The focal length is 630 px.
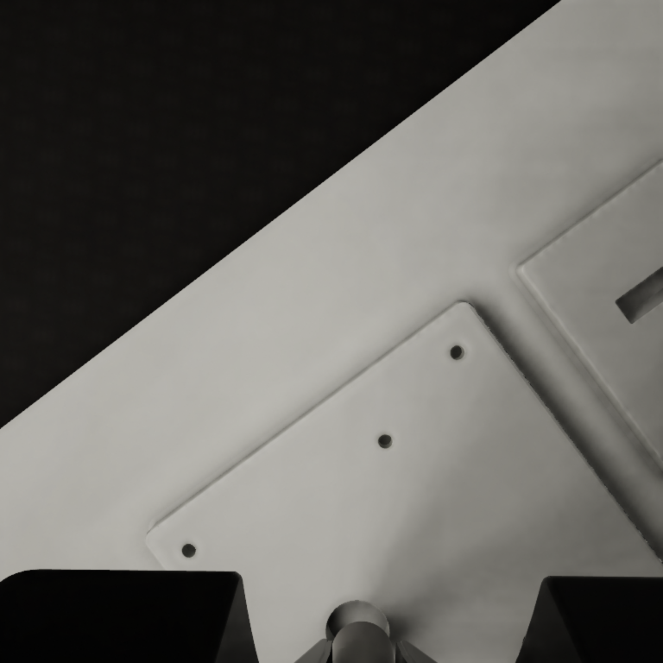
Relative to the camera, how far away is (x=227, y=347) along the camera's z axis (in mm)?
176

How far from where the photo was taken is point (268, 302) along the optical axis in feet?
0.57

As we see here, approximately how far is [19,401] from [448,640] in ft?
0.46

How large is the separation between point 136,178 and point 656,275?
0.15m

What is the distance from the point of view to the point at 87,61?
17.8 centimetres

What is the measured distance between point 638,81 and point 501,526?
125 mm

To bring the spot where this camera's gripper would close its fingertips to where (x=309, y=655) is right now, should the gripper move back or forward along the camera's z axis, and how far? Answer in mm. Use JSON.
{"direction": "back", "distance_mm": 24}

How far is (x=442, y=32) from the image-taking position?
0.17m

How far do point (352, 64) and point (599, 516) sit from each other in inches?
5.55

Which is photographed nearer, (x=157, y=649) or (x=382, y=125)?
(x=157, y=649)

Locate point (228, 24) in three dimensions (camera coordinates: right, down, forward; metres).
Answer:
(-0.029, -0.086, 0.177)

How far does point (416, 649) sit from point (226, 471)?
6.9 cm

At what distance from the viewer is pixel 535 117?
170mm

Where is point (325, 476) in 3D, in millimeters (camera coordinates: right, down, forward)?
(-2, 39, 169)

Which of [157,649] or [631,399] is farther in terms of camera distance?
[631,399]

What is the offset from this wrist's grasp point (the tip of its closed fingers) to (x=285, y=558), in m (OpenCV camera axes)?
(-0.019, -0.015, 0.022)

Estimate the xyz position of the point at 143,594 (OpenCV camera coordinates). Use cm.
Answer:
(-1.4, 2.0, 4.7)

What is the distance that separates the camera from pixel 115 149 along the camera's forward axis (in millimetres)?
180

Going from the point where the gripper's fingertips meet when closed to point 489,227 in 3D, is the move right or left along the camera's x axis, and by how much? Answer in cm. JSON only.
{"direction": "right", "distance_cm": 3.7}

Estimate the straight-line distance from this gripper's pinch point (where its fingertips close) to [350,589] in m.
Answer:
0.02

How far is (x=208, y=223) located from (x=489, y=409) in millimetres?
94

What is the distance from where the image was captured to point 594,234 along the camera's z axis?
16.3 cm

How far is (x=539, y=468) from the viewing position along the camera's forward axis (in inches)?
6.58

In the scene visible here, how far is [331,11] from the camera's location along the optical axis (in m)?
0.18

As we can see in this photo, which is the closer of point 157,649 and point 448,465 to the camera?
point 157,649
